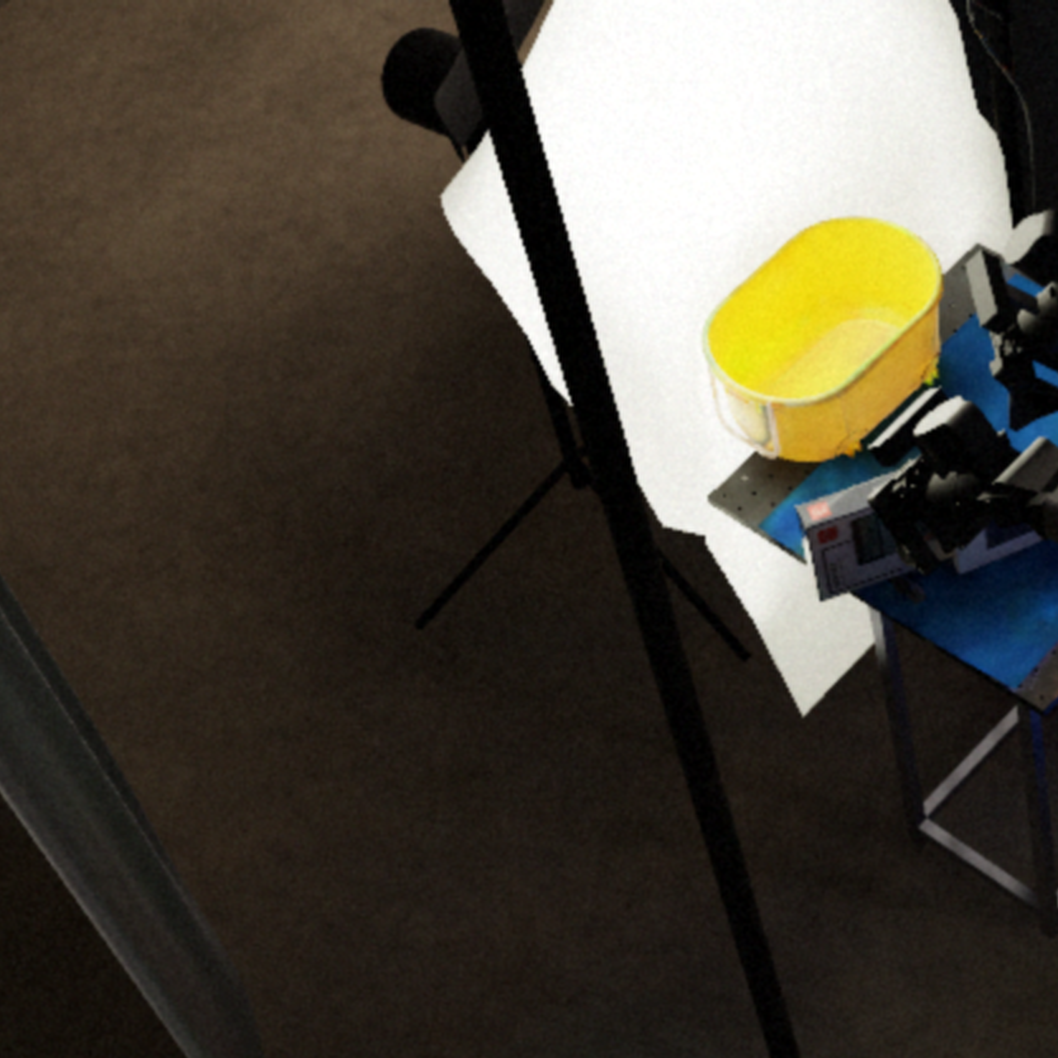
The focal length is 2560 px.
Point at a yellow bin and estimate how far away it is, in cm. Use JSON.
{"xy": [825, 376], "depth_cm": 306.9}
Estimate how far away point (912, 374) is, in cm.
297.9
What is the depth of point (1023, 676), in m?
2.769
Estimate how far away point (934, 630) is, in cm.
282.5
